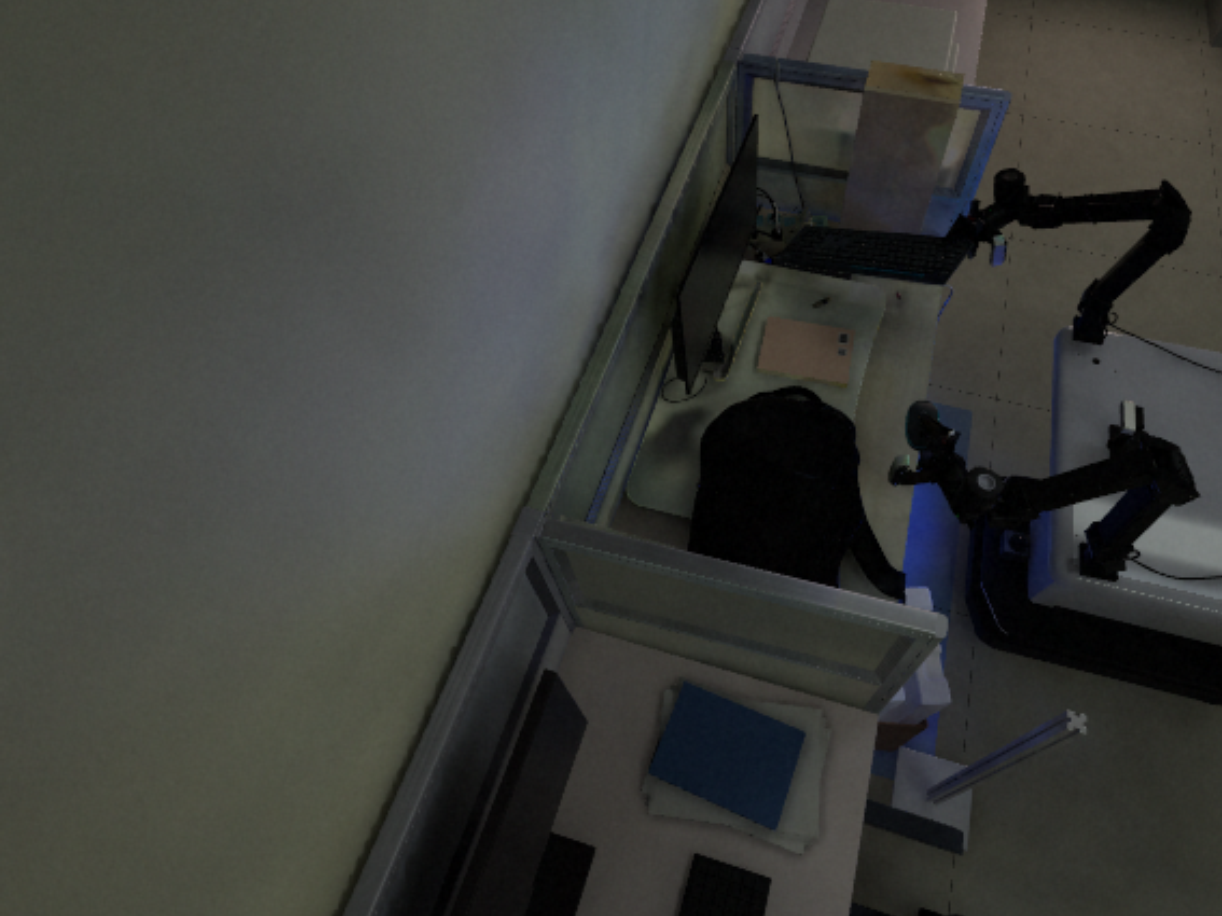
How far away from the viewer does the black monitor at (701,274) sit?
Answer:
5.1 ft.
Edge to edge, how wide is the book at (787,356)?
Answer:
0.7 ft.
